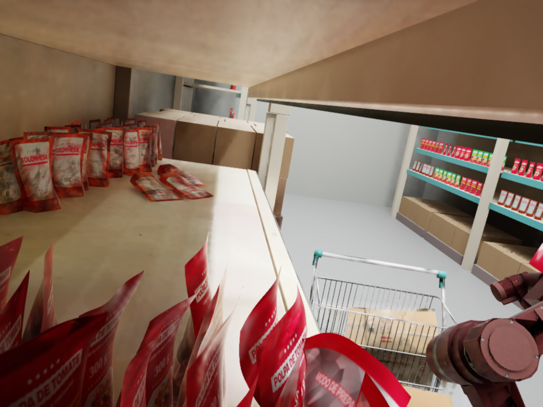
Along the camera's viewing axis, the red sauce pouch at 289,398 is 27 cm out.
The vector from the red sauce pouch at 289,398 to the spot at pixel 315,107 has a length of 51 cm.
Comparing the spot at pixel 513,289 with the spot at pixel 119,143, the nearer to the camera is the spot at pixel 513,289.
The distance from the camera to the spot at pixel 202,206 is 128 cm.
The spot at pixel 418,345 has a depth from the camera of 182 cm.
